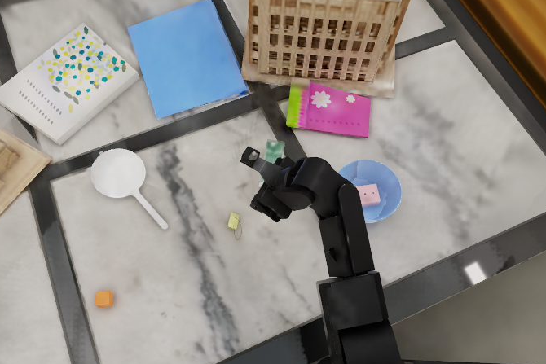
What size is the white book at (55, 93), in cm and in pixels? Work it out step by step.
Actual size ≈ 27.9 cm
Endpoints: (24, 120), (110, 47)
Apparent size = √((110 - 24)² + (120 - 47)²) = 113 px
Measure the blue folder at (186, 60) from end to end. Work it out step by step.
Actual size ≈ 24.1 cm
Endpoints: (142, 76), (231, 45)
Apparent size = √((231 - 142)² + (76 - 45)²) = 94 px
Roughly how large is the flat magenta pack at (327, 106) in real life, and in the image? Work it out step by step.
Actual size ≈ 20.5 cm
Endpoints: (288, 101), (369, 113)
Apparent size = √((369 - 288)² + (113 - 101)²) = 82 px
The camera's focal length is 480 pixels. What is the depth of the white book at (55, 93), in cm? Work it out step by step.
Distance = focal length × actual size / apparent size = 480 × 27.9 / 113 = 118.5 cm
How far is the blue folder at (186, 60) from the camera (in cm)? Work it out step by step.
Distance = focal length × actual size / apparent size = 480 × 24.1 / 94 = 123.1 cm
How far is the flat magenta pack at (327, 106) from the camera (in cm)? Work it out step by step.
Distance = focal length × actual size / apparent size = 480 × 20.5 / 82 = 120.0 cm
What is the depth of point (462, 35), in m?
1.326
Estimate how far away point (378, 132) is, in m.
1.181
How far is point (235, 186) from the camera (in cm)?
110.0
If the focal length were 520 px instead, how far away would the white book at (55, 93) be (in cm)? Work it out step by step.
Distance = focal length × actual size / apparent size = 520 × 27.9 / 113 = 128.4 cm
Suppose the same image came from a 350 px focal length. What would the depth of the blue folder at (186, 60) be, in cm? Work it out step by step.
Distance = focal length × actual size / apparent size = 350 × 24.1 / 94 = 89.7 cm
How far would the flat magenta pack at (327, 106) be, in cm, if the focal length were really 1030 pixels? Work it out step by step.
Distance = focal length × actual size / apparent size = 1030 × 20.5 / 82 = 257.5 cm
